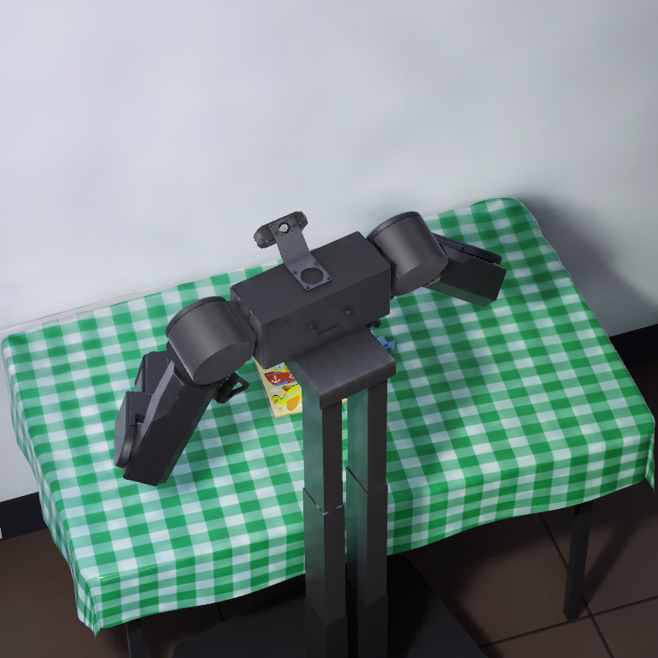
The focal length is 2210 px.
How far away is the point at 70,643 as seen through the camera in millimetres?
5001

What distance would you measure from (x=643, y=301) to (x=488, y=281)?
1.280 metres

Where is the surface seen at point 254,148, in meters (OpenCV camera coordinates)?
(-0.155, -0.376, 4.600)

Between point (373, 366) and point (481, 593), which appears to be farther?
point (481, 593)

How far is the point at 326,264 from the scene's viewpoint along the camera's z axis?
3832 millimetres

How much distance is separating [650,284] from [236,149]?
1.271 meters

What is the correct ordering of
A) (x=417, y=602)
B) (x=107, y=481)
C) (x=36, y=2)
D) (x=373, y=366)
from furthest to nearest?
1. (x=417, y=602)
2. (x=107, y=481)
3. (x=36, y=2)
4. (x=373, y=366)

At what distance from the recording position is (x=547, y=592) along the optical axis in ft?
16.674

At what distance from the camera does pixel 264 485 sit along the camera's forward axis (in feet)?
14.477

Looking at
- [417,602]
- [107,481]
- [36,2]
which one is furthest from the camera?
[417,602]

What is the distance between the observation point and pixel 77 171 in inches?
176.34

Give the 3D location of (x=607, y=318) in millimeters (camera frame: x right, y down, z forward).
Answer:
(680, -26, 5396)

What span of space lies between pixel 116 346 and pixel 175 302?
0.168 m

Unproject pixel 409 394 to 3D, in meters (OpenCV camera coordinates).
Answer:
(0.168, 0.136, 4.571)

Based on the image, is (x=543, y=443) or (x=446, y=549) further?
(x=446, y=549)

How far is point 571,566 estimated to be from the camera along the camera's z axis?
16.060 feet

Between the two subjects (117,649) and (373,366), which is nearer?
(373,366)

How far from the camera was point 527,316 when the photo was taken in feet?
15.480

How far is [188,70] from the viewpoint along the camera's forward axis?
172.81 inches

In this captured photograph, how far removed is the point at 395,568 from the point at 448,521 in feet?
1.239

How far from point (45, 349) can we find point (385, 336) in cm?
71.9

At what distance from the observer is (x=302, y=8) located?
4.376 metres

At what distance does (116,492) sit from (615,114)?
1417 millimetres
